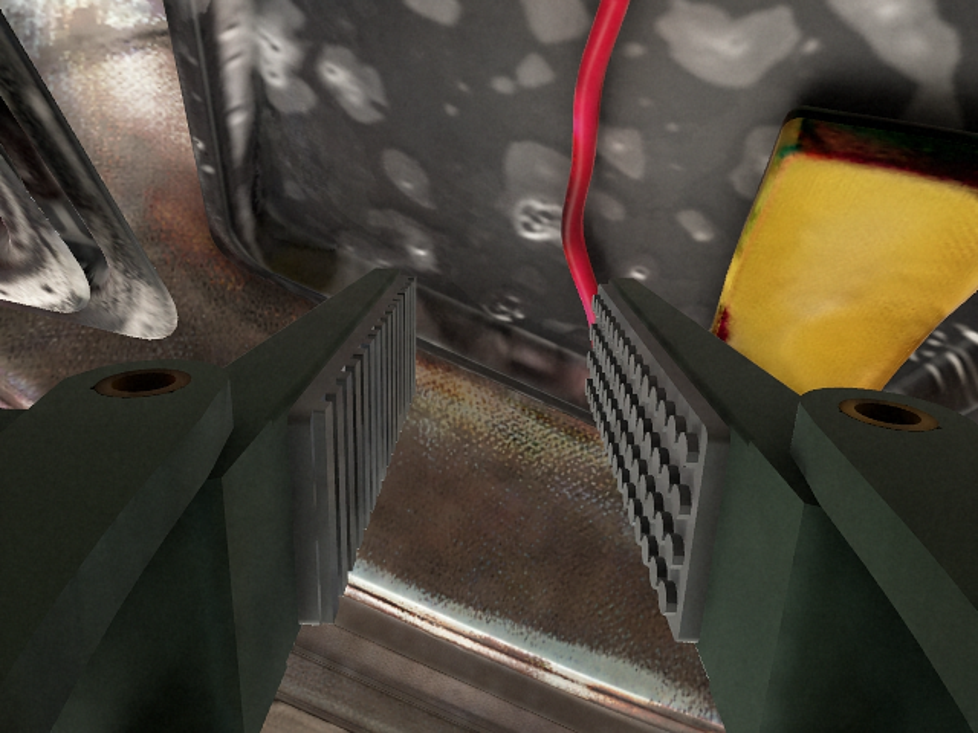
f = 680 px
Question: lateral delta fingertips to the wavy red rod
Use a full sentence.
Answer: For the fingers to line up with the wavy red rod, the hand should shift 2.2 cm right.

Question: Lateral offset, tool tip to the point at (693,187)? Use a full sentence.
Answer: The left/right displacement of the point at (693,187) relative to the tool tip is 5.6 cm right.

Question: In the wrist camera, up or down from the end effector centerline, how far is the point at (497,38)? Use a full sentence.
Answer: In the wrist view, the vertical jog that puts the tool tip in line with the point at (497,38) is 6.2 cm up.

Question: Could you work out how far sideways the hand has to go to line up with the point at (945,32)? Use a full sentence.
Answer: Lining my fingers up with the point at (945,32) takes a sideways move of 9.6 cm right.

